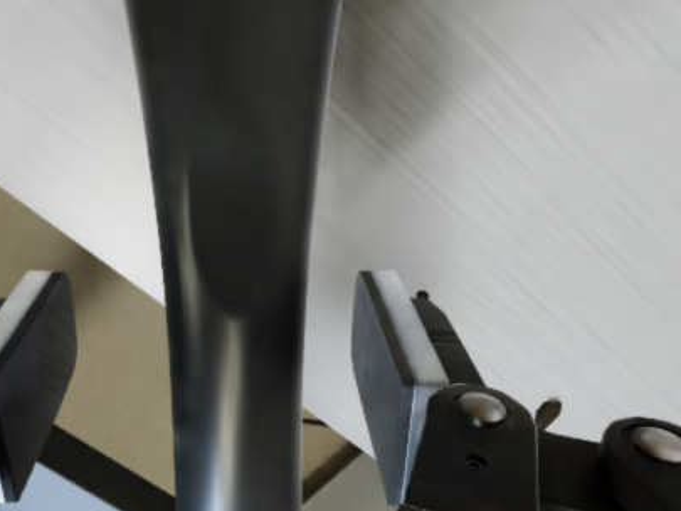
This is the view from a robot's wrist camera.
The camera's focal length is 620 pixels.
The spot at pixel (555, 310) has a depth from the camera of 20.3 centimeters.
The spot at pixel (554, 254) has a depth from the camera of 19.5 centimeters.
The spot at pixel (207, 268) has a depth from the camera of 10.2 centimeters.
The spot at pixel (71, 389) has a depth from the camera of 123.1 centimeters.
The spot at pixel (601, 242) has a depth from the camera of 19.6 centimeters.
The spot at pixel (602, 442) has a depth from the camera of 7.6 centimeters.
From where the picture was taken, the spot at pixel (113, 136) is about 16.1 centimeters away.
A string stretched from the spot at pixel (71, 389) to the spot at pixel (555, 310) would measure 123.5 centimeters.
